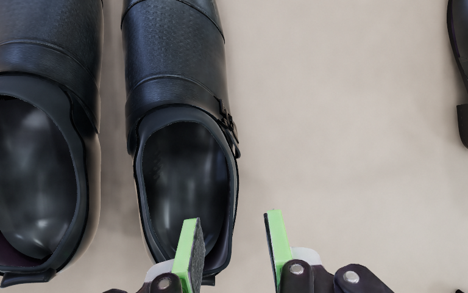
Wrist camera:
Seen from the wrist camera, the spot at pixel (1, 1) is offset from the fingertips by 15cm to the left.
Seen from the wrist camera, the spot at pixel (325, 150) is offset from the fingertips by 10cm to the right.
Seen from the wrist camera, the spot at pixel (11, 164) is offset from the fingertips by 16cm to the left.
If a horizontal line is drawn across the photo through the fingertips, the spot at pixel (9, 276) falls below it.
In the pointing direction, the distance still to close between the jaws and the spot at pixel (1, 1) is 8cm.
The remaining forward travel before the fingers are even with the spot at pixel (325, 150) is 16cm.
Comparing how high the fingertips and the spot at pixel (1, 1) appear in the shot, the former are lower.
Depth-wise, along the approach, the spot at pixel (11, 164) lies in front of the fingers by 6cm.
